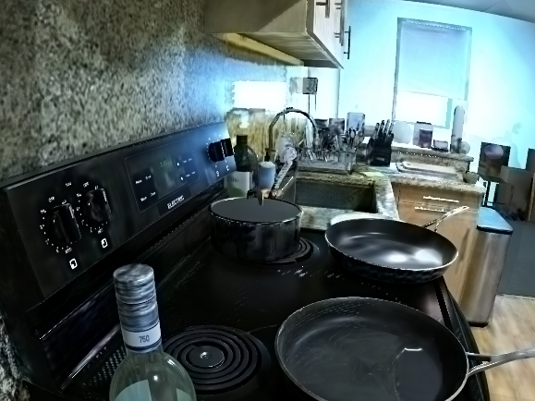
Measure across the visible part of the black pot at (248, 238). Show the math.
Physical size ≈ 20.0 cm
Opposite edges: (210, 237), (300, 232)
Size in the image = √((300 - 210)² + (237 - 232)²) = 90 px
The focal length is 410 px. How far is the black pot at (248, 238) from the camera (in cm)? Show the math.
Distance = focal length × physical size / size in the image = 410 × 20.0 / 90 = 91.1 cm
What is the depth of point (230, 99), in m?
1.27
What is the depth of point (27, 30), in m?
0.43
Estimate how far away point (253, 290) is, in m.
0.79
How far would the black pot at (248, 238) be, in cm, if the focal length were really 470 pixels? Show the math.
Distance = focal length × physical size / size in the image = 470 × 20.0 / 90 = 104.4 cm
